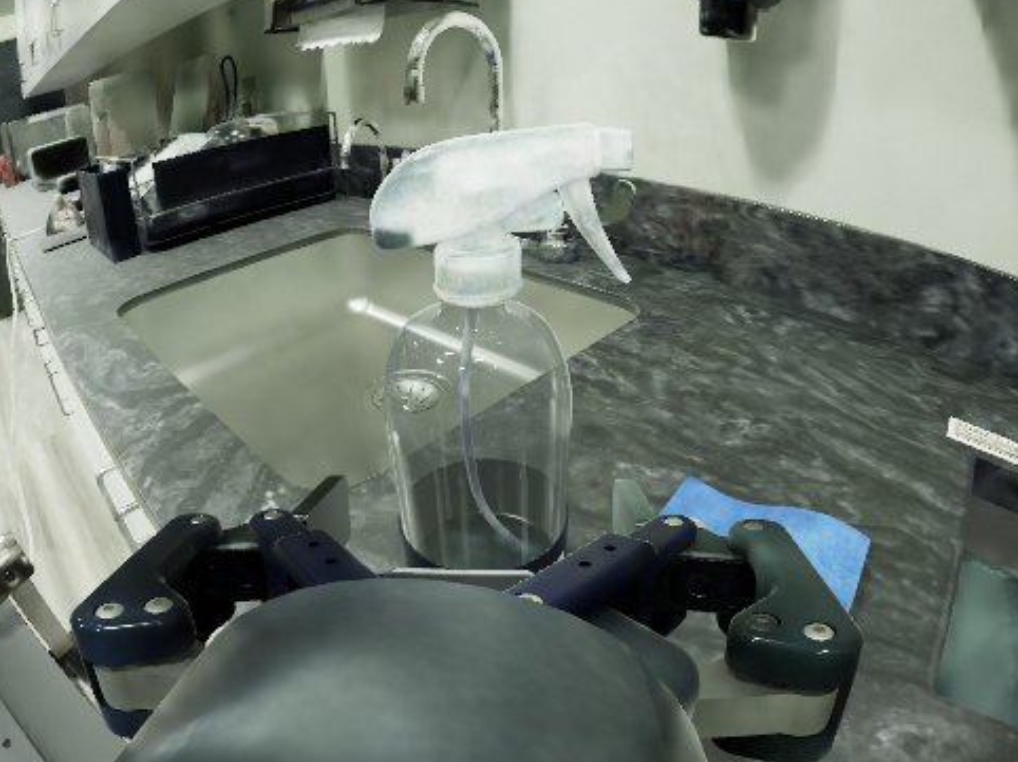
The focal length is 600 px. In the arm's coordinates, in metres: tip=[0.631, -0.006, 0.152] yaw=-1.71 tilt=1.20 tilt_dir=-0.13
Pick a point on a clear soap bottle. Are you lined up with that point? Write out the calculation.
Clear soap bottle: at (493, 442)
Where the gripper would land if lowered straight down: (492, 666)
Offset right in the picture ≈ 0.004 m
Offset up in the picture ≈ 0.014 m
Picture right, in the arm's axes = (cos(yaw), sin(yaw)) = (cos(-1.71), sin(-1.71)) = (-0.139, -0.990)
Picture up, in the arm's axes = (-sin(yaw), cos(yaw)) = (0.990, -0.139)
Move = offset right × picture right + offset up × picture up = 0.004 × (-0.139, -0.990) + 0.014 × (0.990, -0.139) = (0.013, -0.006) m
Target = tip + move = (0.631, -0.006) + (0.013, -0.006) = (0.644, -0.012) m
Length of the move = √(0.013² + (-0.006)²) = 0.014 m
Lined up (within 0.02 m)? 0.014 < 0.02, so yes
